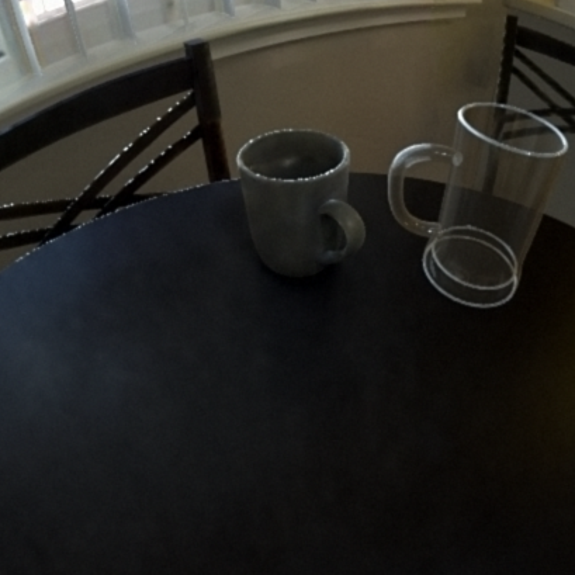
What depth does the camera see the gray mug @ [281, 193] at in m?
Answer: roughly 0.312 m
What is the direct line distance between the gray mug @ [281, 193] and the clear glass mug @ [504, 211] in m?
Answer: roughly 0.164 m
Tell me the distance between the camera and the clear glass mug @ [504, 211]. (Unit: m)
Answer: roughly 0.289 m
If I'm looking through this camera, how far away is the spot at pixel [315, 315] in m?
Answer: roughly 0.359 m
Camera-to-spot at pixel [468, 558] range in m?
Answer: roughly 0.218 m
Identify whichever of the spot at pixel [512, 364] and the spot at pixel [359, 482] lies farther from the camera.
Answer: the spot at pixel [512, 364]
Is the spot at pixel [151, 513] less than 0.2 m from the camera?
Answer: no
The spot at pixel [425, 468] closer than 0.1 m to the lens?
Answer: no
